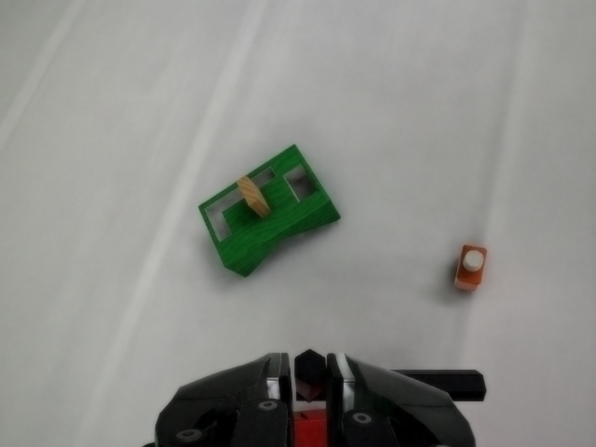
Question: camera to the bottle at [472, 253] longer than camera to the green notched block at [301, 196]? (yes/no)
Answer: no

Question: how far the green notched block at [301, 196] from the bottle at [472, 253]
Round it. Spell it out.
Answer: twelve centimetres

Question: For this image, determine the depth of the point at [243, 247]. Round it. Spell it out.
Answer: twenty-seven centimetres

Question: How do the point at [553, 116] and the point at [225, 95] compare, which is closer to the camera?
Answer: the point at [553, 116]

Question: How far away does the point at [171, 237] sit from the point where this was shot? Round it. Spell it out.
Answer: thirty-four centimetres

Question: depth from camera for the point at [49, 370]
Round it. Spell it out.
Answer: thirty-three centimetres

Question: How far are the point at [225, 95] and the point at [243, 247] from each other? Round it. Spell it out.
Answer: eighteen centimetres

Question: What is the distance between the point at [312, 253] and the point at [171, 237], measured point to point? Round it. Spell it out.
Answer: thirteen centimetres

